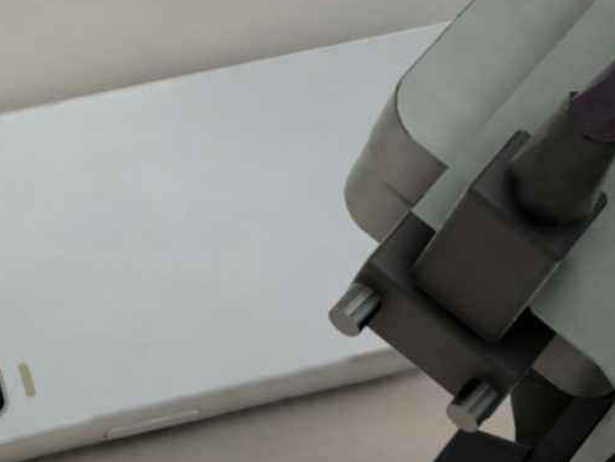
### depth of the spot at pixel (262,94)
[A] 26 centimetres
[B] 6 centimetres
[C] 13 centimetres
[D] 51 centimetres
D

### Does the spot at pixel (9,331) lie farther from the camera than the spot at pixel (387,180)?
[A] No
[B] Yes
B

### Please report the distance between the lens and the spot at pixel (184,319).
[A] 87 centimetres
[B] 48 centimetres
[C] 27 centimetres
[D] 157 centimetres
B

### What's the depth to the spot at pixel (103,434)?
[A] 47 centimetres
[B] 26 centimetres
A

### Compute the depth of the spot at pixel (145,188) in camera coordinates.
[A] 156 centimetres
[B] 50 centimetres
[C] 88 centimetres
B

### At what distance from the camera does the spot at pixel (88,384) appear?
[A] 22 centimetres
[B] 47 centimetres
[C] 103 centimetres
B

